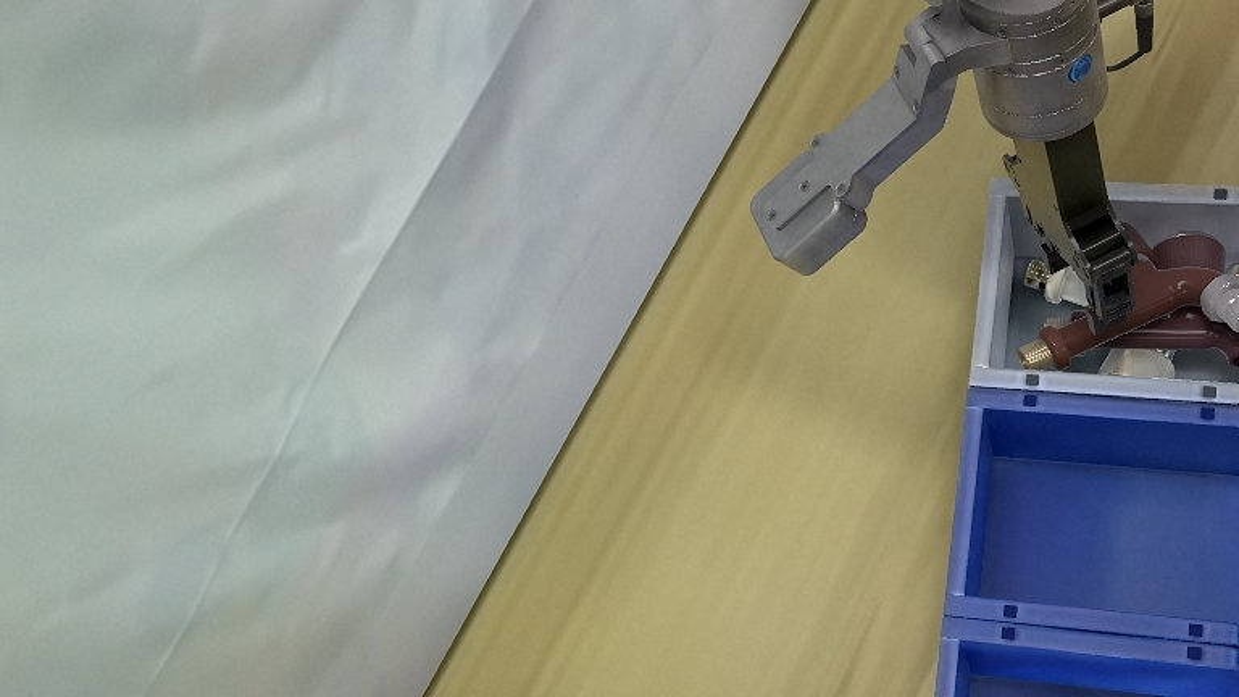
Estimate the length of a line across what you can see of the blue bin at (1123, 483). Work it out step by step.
True size ≈ 12.3 cm
Edges: (1090, 632), (1115, 396)
Size in the image = √((1115 - 1090)² + (632 - 396)²) = 237 px
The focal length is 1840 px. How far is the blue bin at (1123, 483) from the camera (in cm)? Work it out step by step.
Distance from the camera = focal length × true size / size in the image = 1840 × 12.3 / 237 = 95.5 cm
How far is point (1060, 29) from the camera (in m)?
0.762
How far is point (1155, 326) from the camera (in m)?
0.979
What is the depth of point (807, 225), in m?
0.825
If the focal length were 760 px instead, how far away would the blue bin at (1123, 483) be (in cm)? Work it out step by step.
Distance from the camera = focal length × true size / size in the image = 760 × 12.3 / 237 = 39.4 cm
